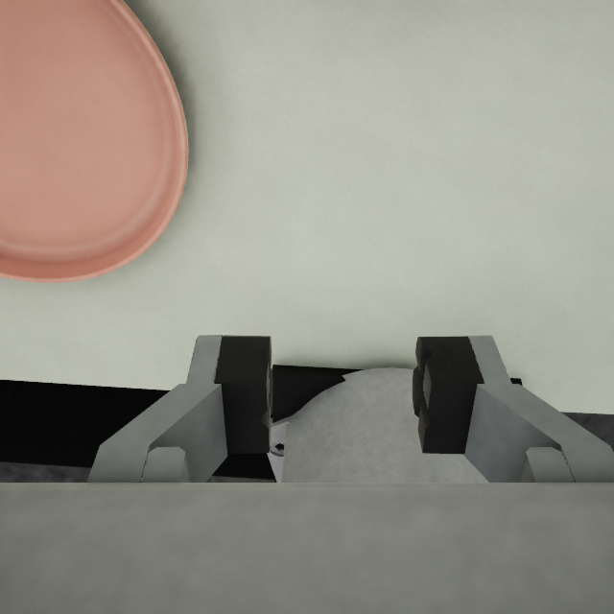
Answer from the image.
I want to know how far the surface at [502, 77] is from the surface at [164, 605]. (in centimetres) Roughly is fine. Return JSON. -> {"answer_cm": 32}
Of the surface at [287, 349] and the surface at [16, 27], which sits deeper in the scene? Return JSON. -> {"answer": "surface at [287, 349]"}
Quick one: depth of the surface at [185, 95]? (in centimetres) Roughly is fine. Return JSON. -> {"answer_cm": 35}
